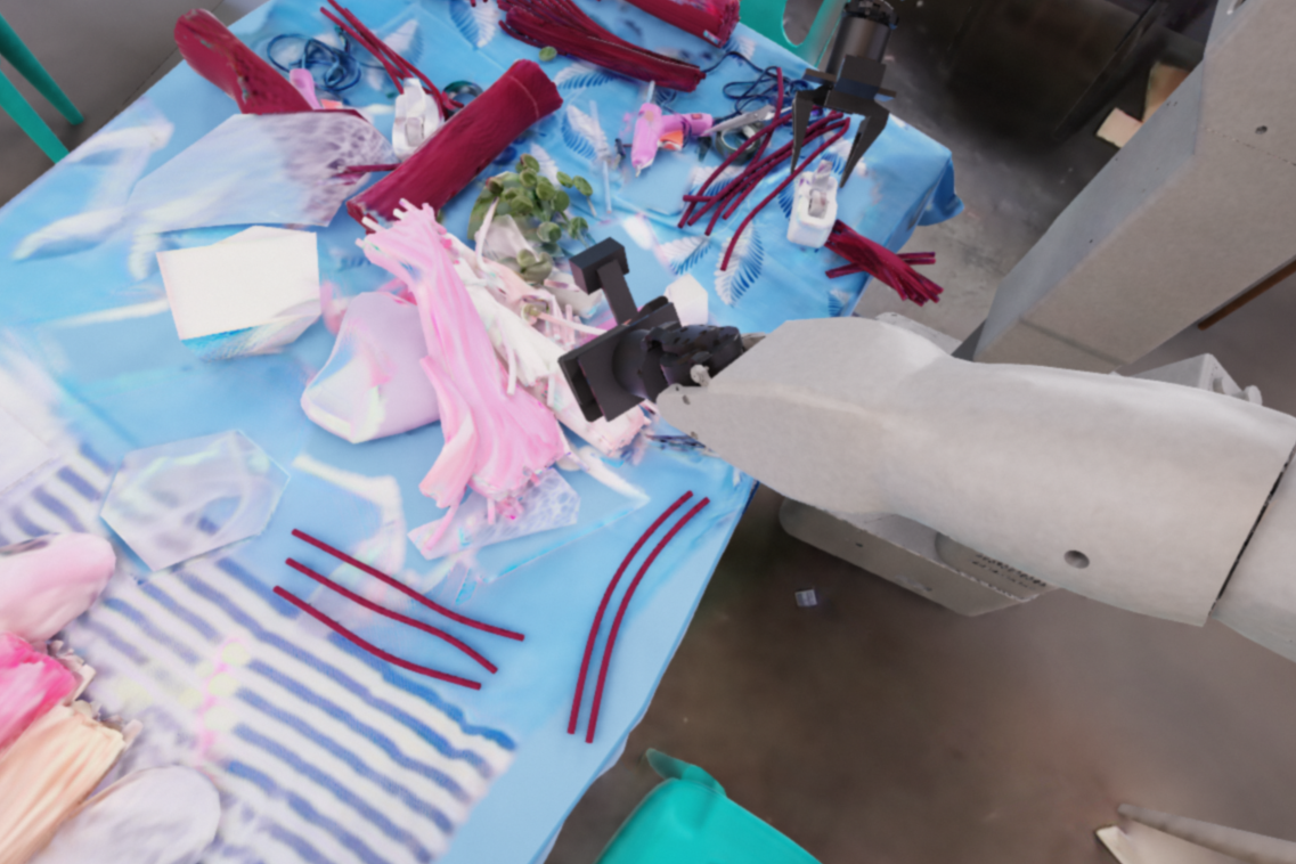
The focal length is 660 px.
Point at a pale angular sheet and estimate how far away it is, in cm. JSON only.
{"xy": [253, 148], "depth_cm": 79.5}
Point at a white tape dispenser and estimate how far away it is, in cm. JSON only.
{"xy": [818, 209], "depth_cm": 84.6}
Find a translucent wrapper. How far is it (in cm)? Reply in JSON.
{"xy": [176, 526], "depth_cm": 71.1}
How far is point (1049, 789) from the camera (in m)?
1.408
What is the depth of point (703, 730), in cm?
139.2
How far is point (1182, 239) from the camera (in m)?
0.698
